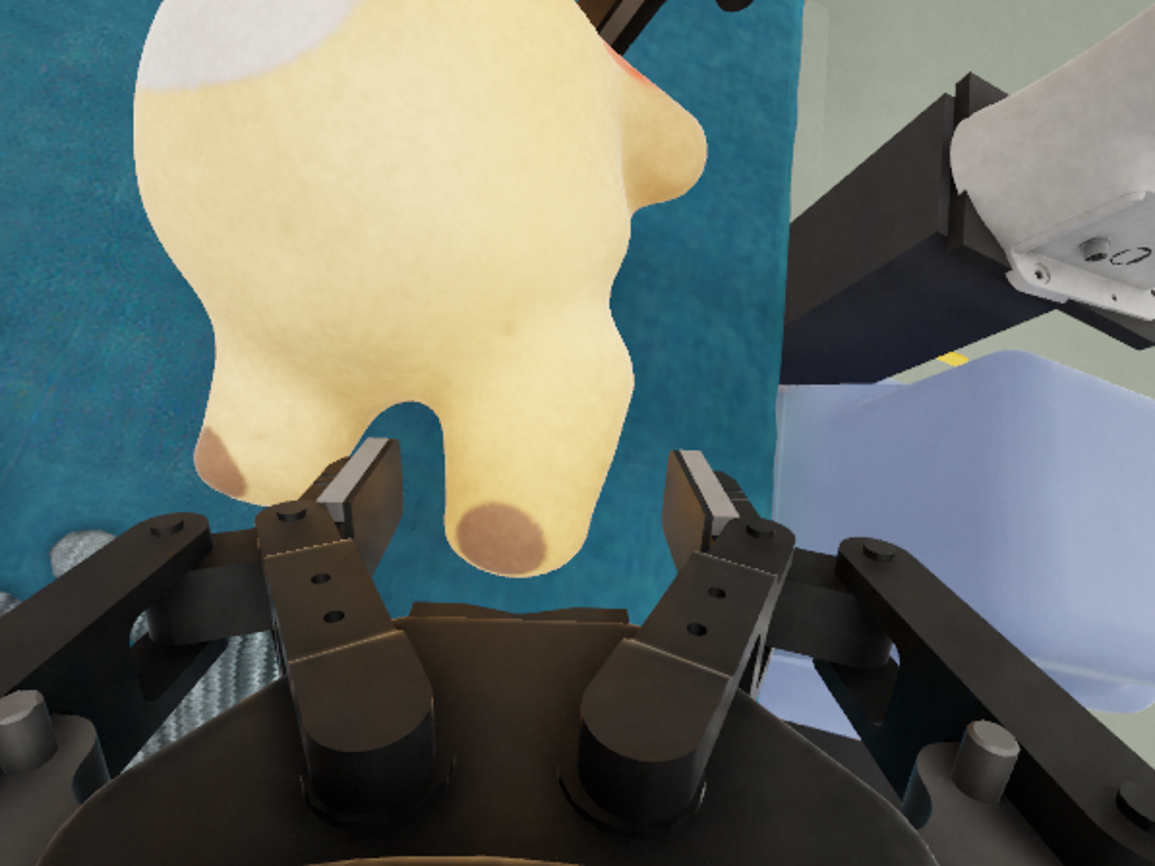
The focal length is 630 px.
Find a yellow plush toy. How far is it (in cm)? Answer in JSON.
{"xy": [370, 200], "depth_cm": 11.7}
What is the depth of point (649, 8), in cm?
17.6
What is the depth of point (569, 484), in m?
0.149
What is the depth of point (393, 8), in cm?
11.0
